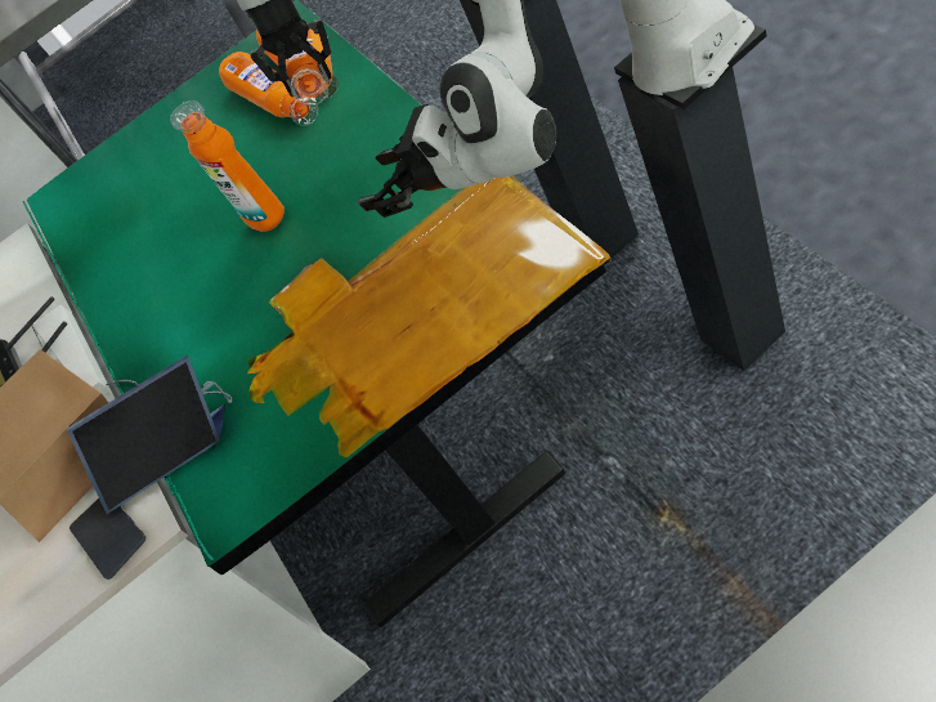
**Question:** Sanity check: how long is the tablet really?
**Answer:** Approximately 0.23 m.

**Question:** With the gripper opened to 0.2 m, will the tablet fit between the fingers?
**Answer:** yes

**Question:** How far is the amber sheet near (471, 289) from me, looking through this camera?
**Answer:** 1.73 m from the camera.

